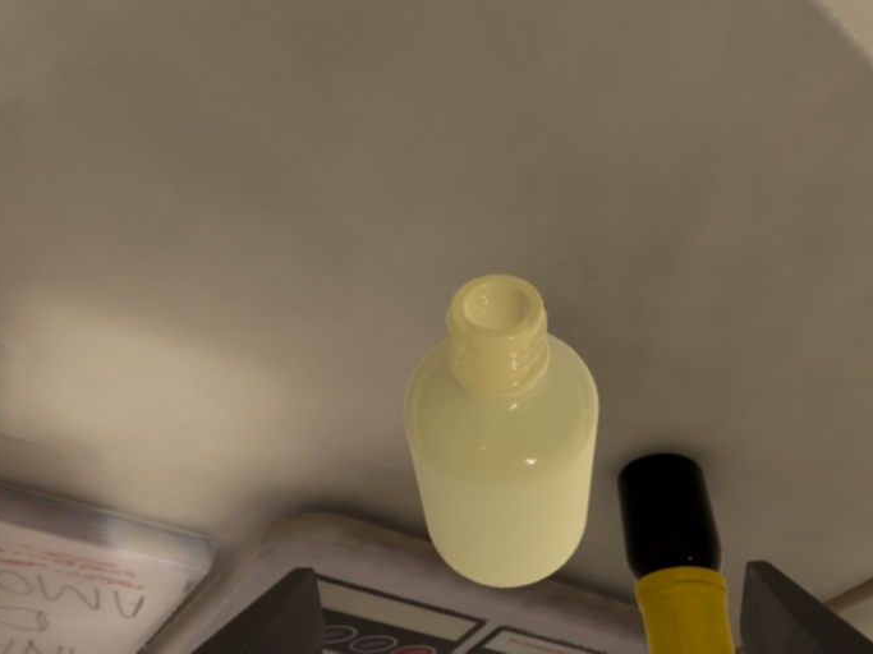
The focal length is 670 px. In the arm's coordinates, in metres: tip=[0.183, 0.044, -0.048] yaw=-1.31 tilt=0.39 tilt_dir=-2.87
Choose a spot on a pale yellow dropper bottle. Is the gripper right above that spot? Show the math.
Pale yellow dropper bottle: at (504, 506)
Going straight down, the gripper lands at: (525, 429)
Gap right in the image: about -0.004 m
Gap up in the image: about -0.014 m
Image right, in the arm's axes = (cos(yaw), sin(yaw)) = (cos(-1.31), sin(-1.31)) = (0.258, -0.966)
Image up, in the arm's axes = (-sin(yaw), cos(yaw)) = (0.966, 0.258)
Move = gap right * image right + gap up * image up = -0.004 * (0.258, -0.966) + (-0.014) * (0.966, 0.258) = (-0.015, 0.000) m
Target = tip + move = (0.183, 0.044) + (-0.015, 0.000) = (0.168, 0.044) m
Distance to move = sqrt((-0.015)^2 + 0.000^2) = 0.015 m
Lined up (within 0.02 m)? 0.015 < 0.02, so yes
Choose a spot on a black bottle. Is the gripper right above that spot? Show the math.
Black bottle: at (666, 547)
Going straight down, the gripper lands at: (525, 429)
Gap right in the image: about 0.035 m
Gap up in the image: about -0.059 m
Image right, in the arm's axes = (cos(yaw), sin(yaw)) = (cos(-1.31), sin(-1.31)) = (0.258, -0.966)
Image up, in the arm's axes = (-sin(yaw), cos(yaw)) = (0.966, 0.258)
Move = gap right * image right + gap up * image up = 0.035 * (0.258, -0.966) + (-0.059) * (0.966, 0.258) = (-0.048, -0.049) m
Target = tip + move = (0.183, 0.044) + (-0.048, -0.049) = (0.135, -0.005) m
Distance to move = sqrt((-0.048)^2 + (-0.049)^2) = 0.069 m
Lined up (within 0.02 m)? 0.069 >= 0.02, so no
